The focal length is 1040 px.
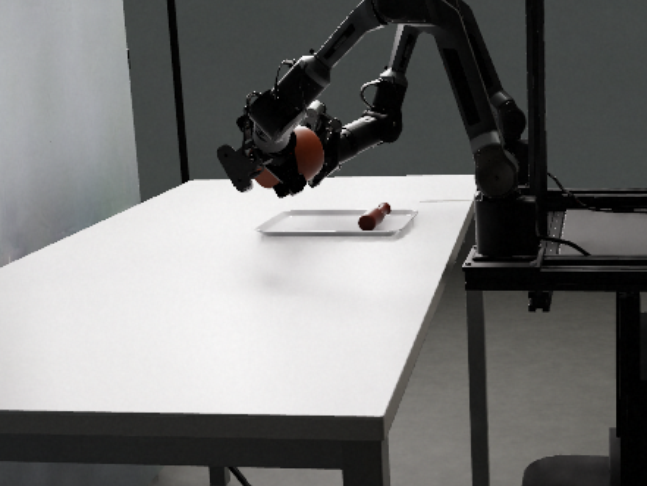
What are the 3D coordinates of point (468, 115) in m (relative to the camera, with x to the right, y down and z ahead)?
(0.208, -0.183, 1.476)

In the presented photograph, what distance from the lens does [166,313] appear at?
135.9 cm

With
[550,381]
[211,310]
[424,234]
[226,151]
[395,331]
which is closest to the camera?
[395,331]

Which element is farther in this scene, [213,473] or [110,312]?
[213,473]

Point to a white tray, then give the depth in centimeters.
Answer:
(339, 218), 189.4 centimeters

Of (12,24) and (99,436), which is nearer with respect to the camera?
(99,436)

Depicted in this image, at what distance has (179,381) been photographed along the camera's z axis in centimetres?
110.2

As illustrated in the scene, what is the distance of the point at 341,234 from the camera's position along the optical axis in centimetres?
174.5

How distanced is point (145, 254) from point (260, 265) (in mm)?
225

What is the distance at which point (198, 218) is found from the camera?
6.561 feet

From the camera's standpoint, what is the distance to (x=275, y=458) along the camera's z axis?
1027mm

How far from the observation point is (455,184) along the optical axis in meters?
2.218

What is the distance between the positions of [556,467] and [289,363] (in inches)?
45.02

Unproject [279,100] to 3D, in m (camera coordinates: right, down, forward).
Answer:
(-0.064, -0.207, 1.514)

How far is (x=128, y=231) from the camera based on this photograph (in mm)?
1911

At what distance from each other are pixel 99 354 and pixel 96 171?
117.8 cm

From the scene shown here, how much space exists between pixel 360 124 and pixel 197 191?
1.704ft

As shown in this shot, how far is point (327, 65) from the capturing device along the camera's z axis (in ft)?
4.943
